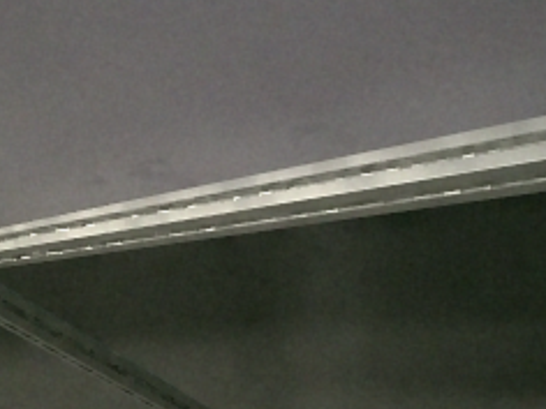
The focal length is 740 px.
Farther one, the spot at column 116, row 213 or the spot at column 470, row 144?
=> spot at column 116, row 213
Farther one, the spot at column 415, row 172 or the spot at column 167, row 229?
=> spot at column 167, row 229
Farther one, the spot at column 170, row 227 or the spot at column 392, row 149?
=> spot at column 170, row 227
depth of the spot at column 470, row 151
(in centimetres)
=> 44.6
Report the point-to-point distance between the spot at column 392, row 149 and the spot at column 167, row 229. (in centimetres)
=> 19.2
